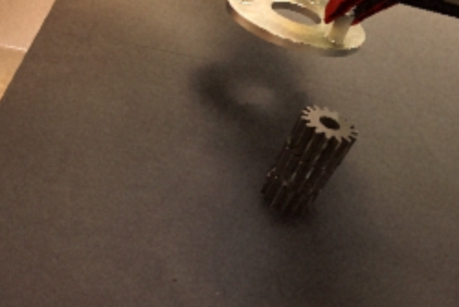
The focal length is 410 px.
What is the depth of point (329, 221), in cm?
33.7
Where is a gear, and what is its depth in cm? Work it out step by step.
Pixel: (329, 131)
Endpoints: (295, 124), (348, 151)
Apparent size = sqrt((348 - 295)**2 + (151 - 124)**2) = 59 px
Real size ~ 4.1 cm
Depth = focal length * real size / apparent size = 410 * 4.1 / 59 = 28.5 cm
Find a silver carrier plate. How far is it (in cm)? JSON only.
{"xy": [338, 37], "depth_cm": 35.9}
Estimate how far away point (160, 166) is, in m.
0.335
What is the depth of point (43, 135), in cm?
32.8
